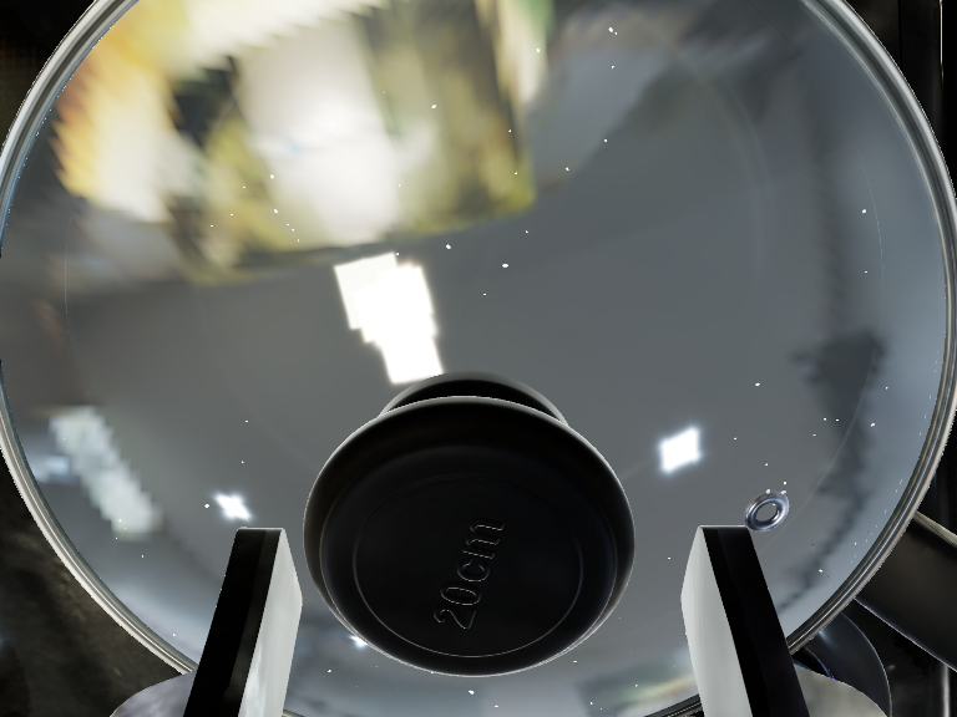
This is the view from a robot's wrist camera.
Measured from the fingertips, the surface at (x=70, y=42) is 113 mm away.
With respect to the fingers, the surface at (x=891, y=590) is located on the right.
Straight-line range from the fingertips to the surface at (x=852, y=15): 108 mm.
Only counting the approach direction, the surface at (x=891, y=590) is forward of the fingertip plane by 41 mm.
